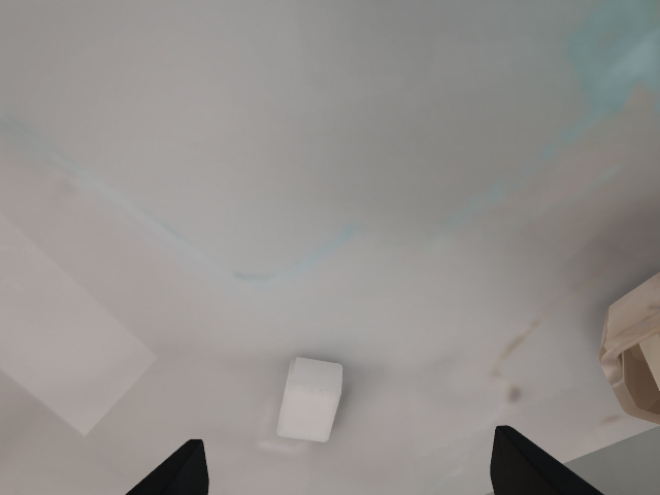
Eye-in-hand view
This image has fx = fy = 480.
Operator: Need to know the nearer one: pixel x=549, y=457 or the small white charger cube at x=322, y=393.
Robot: Pixel x=549, y=457.
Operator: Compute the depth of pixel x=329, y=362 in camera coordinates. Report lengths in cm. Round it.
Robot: ~30cm.
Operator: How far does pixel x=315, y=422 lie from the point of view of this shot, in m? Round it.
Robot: ~0.30m.
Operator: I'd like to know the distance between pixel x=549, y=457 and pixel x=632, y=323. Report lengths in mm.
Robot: ~182mm.
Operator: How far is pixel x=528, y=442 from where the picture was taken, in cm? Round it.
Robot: ~9cm.
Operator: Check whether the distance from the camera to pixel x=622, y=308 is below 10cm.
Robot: No.
